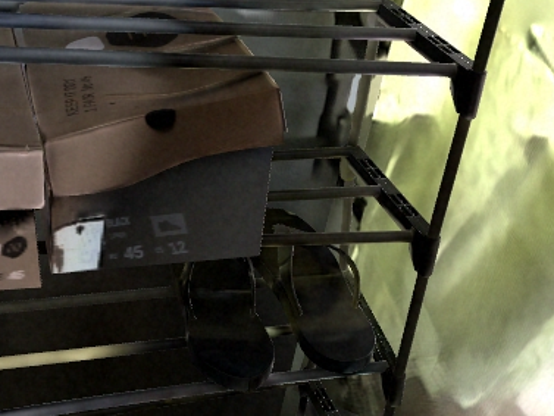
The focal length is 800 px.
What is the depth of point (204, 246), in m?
0.665
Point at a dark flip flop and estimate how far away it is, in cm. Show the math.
Position in the image: (326, 307)
Edge pixels: (288, 321), (360, 280)
Size in pixels = √((360 − 288)² + (321 − 280)²) = 83 px
Physical size ≈ 9.6 cm
Depth = focal length × physical size ÷ size in pixels = 800 × 9.6 ÷ 83 = 92.5 cm
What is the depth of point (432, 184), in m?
1.089
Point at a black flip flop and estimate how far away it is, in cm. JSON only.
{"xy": [216, 287], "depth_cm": 90.2}
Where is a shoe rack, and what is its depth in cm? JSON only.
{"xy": [404, 216], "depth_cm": 79.5}
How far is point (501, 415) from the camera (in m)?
1.263
